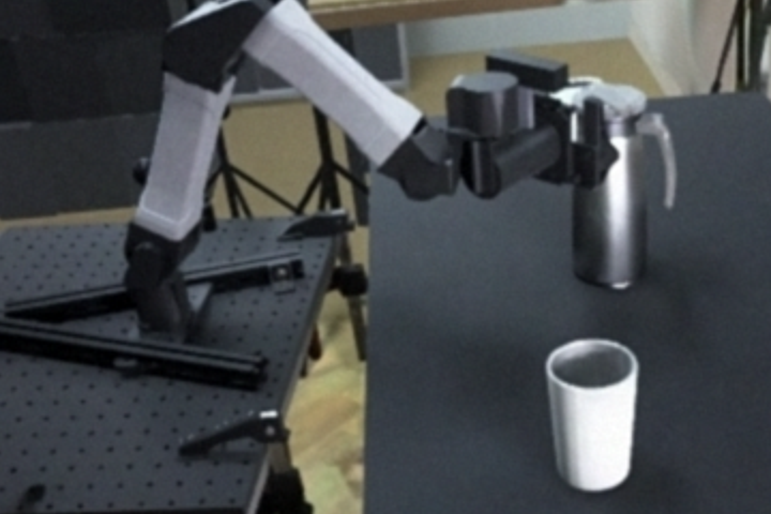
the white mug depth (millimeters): 1012
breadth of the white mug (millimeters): 76
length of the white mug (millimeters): 144
